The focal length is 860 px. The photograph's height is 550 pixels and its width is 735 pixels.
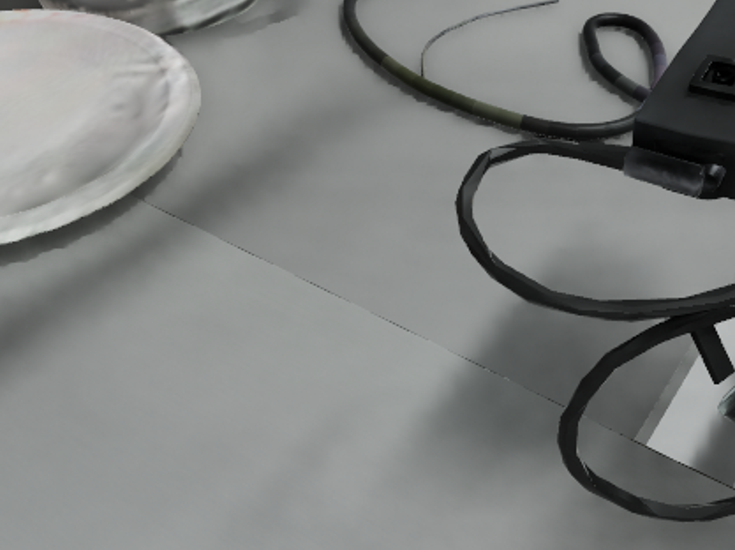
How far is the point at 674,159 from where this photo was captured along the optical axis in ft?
0.798

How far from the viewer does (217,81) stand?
54.0cm

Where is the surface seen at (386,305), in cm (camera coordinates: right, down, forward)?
(0.9, 1.4, 38.7)

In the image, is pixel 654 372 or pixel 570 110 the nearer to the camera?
pixel 654 372

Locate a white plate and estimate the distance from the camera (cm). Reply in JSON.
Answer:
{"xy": [51, 118], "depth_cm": 50.4}

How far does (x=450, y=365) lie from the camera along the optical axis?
1.176ft

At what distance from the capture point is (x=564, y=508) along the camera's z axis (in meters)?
0.305

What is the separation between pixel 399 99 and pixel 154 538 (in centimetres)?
31.1

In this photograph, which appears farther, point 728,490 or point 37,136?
point 37,136

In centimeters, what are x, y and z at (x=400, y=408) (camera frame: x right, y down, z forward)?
(1.3, 5.3, 34.2)

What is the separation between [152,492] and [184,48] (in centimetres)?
34.7

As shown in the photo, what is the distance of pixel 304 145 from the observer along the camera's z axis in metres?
0.486

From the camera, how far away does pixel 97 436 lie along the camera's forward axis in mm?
334

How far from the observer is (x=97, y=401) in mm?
348

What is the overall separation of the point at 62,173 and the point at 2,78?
0.390 feet

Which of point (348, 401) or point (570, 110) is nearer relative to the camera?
point (348, 401)

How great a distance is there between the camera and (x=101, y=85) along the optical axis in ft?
1.747

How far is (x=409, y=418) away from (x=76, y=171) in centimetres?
23.8
